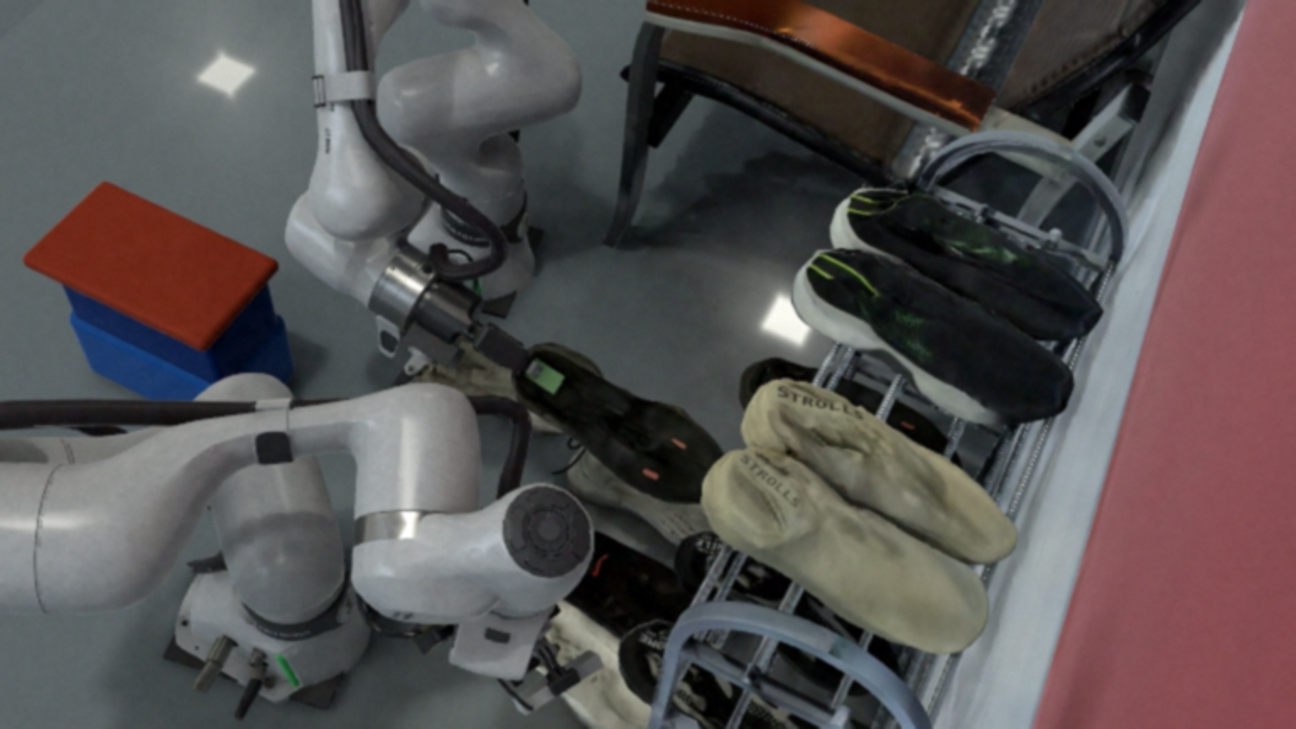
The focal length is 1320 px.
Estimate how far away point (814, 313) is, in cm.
121.6
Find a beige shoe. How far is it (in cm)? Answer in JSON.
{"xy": [934, 593], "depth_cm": 106.3}
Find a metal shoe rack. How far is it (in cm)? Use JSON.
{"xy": [885, 684], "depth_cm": 93.2}
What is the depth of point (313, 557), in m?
1.212
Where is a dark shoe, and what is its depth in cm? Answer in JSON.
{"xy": [645, 429], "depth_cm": 147.7}
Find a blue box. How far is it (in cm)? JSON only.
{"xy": [125, 292], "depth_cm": 153.7}
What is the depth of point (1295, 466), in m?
0.448
